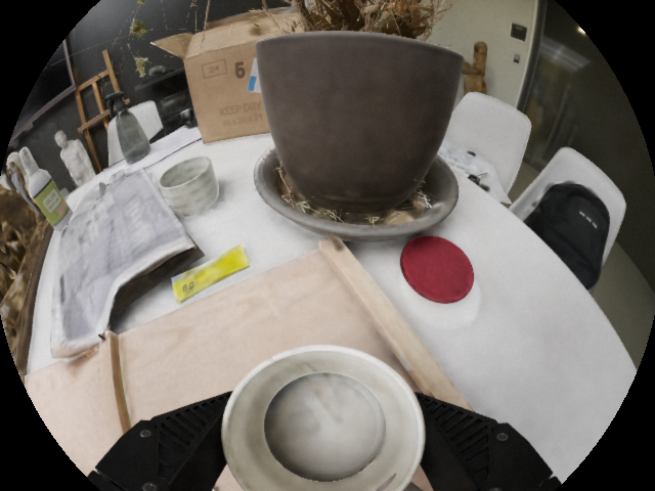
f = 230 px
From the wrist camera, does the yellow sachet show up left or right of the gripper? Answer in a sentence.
That's left.

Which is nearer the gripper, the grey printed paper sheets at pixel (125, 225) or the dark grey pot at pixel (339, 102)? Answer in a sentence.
The dark grey pot — that one's closer.

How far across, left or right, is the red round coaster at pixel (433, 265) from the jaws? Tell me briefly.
For the red round coaster: 11.5 centimetres right.

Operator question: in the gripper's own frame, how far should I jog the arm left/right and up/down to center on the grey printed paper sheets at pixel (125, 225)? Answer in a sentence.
Go 29.8 centimetres left and 13.0 centimetres up.

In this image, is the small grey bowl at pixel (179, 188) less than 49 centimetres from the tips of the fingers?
Yes.

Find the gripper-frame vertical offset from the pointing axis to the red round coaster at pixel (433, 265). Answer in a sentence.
It's 7.7 centimetres up.

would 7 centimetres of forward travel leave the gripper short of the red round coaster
Yes.

